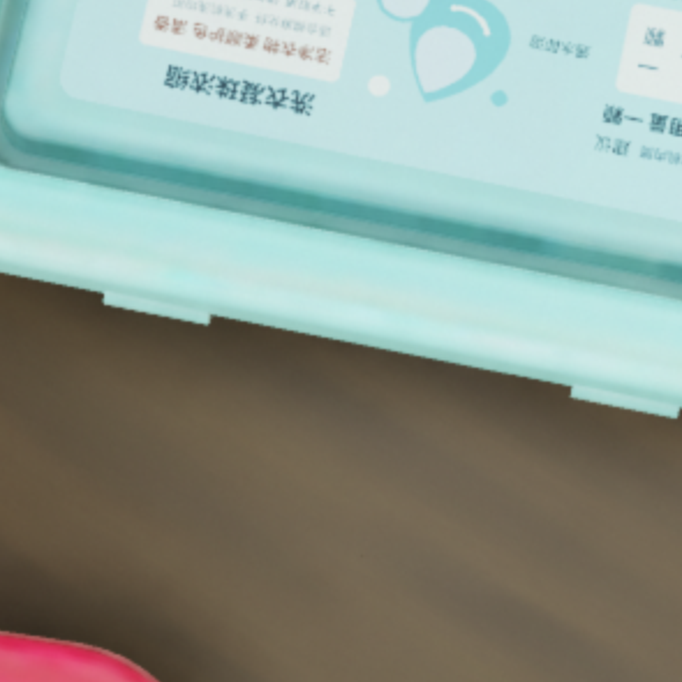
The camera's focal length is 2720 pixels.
Q: Looking at this photo, is the surface at (380, 33) farther from the camera than the surface at (47, 410)?
A: No.
Q: Less than 30 inches between the lens and the surface at (218, 264)?
A: Yes.
Q: The turquoise plastic lidded box at pixel (574, 125) and the surface at (82, 257): distance? (Unit: inches) Digits only.
A: 3.4
